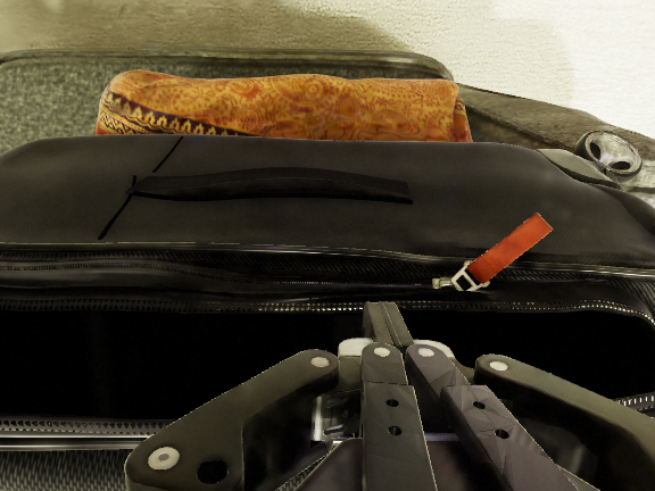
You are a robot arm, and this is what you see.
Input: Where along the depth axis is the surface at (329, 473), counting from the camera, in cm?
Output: around 8.2 cm
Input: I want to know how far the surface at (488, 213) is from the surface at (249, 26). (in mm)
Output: around 787 mm
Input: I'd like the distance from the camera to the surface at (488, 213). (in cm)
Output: around 25.8 cm
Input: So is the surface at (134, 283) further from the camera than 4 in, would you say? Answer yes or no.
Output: yes
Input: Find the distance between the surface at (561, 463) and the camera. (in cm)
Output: around 10.8 cm
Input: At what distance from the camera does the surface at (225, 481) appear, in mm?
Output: around 76 mm
